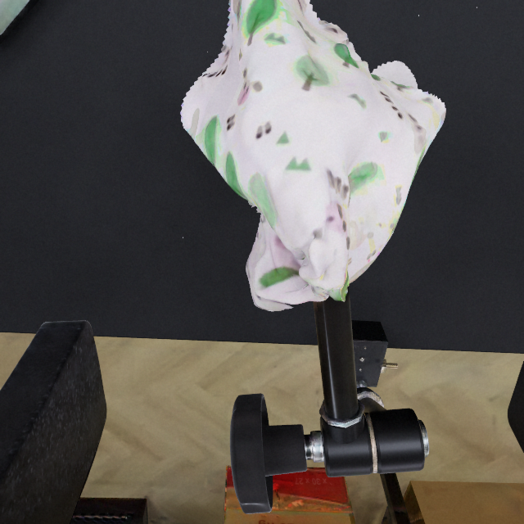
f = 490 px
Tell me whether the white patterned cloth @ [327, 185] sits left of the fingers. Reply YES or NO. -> NO
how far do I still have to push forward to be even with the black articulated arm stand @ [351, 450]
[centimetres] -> Approximately 12.5 cm.
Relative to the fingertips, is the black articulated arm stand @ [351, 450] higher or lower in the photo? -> The black articulated arm stand @ [351, 450] is lower in the photo.
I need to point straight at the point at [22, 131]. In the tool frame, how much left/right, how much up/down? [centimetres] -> The gripper should go 21.6 cm left and 5.5 cm down.
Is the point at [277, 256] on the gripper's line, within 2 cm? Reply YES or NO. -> NO
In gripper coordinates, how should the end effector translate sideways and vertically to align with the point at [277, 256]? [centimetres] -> Shift 0.2 cm left and 4.4 cm down.
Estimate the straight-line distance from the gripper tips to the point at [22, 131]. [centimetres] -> roughly 42.0 cm
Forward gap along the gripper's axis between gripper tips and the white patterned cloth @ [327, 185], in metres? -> 0.066 m more.
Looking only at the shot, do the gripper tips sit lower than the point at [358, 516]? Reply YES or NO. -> NO.
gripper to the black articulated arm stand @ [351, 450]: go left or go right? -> I'm going with right.
